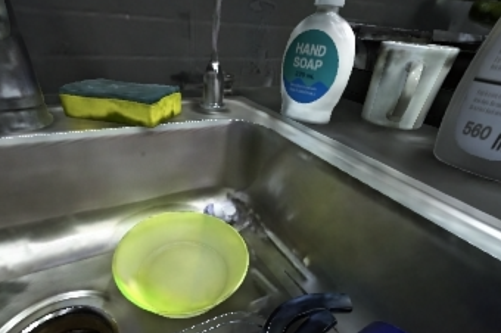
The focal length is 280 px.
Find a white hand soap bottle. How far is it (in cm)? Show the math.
Location: (324, 61)
Endpoints: (299, 24), (355, 38)
Apparent size = √((355 - 299)² + (38 - 24)²) = 58 px
Actual size ≈ 6.0 cm
Distance from the camera = focal length · actual size / apparent size = 280 · 6.0 / 58 = 29.0 cm
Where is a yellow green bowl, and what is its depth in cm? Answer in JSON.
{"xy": [195, 255], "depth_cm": 30.4}
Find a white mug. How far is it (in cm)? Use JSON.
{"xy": [404, 74], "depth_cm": 30.8}
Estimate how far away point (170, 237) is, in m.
0.310
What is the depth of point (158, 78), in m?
0.423
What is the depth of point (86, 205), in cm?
30.3
